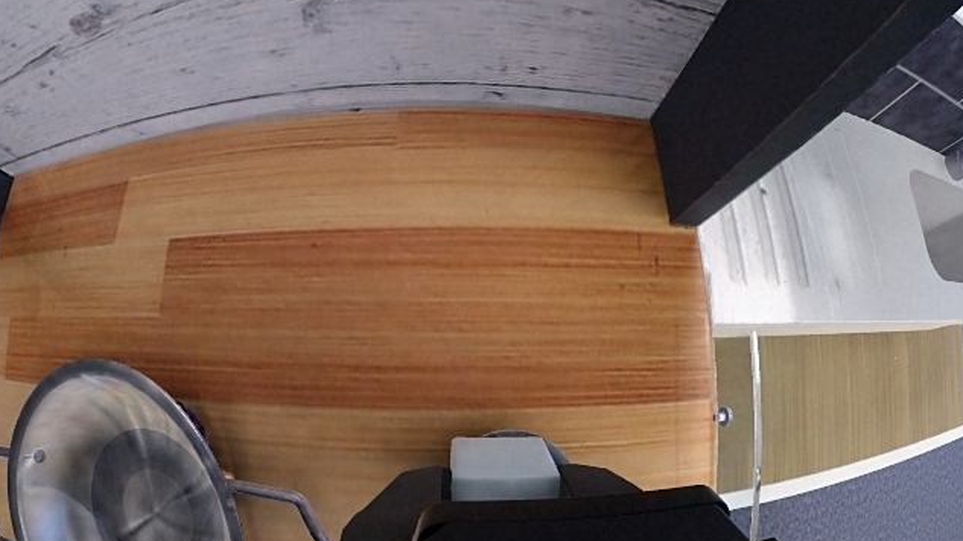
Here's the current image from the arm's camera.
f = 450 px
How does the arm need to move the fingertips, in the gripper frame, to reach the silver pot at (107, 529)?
5.3 inches left, 1.4 inches down, 0.2 inches forward

